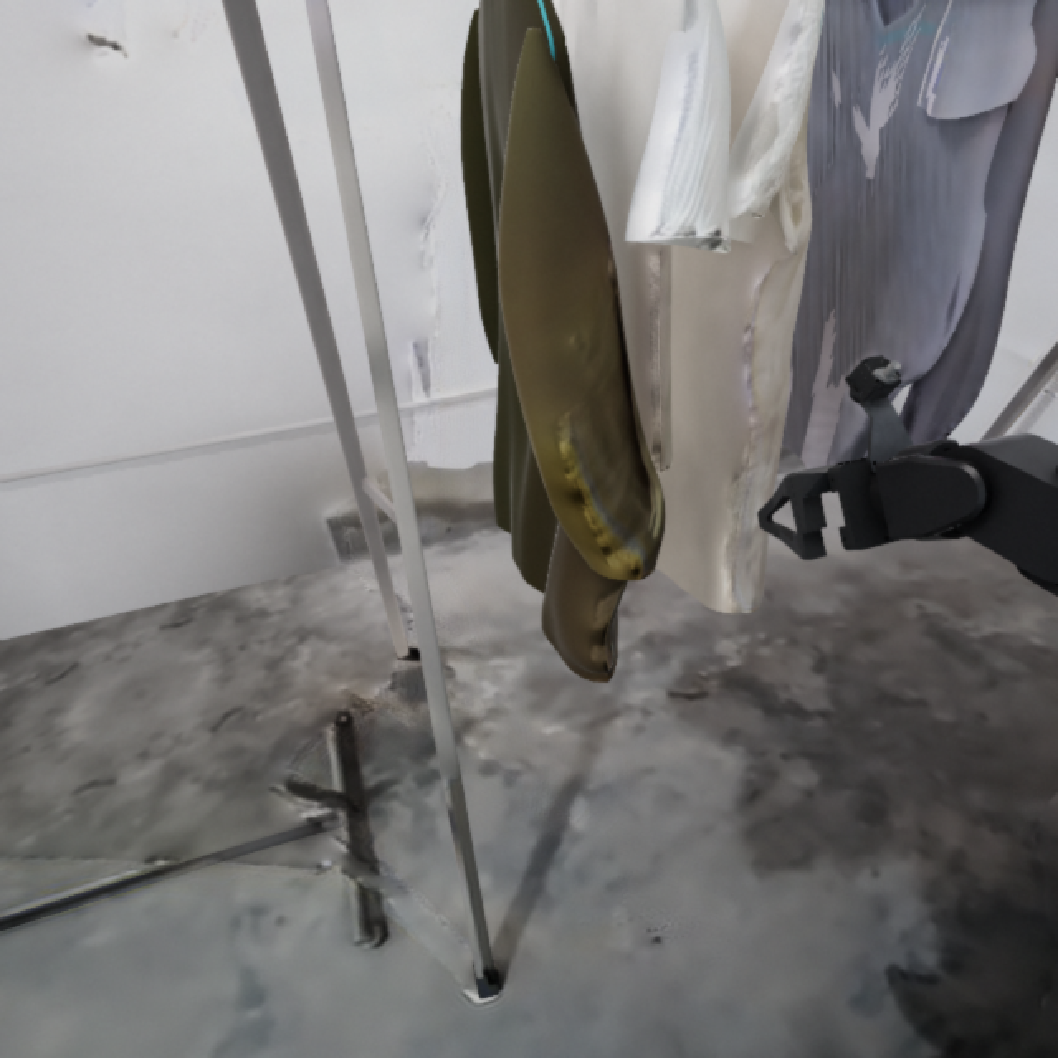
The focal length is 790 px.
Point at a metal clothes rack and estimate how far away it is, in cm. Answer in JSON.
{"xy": [250, 68], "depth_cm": 67.9}
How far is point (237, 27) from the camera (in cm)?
65.1
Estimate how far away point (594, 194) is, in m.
0.562
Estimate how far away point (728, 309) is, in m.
0.697
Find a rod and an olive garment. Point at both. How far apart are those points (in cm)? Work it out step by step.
Rod: pixel (331, 824), depth ≈ 136.3 cm
Olive garment: pixel (551, 437), depth ≈ 63.9 cm
Difference across the image ≈ 68.4 cm
Depth difference = 136.3 − 63.9 = 72.4 cm
Total distance = √(difference across the image² + depth difference²) = √(68.4² + 72.4²) = 99.6 cm
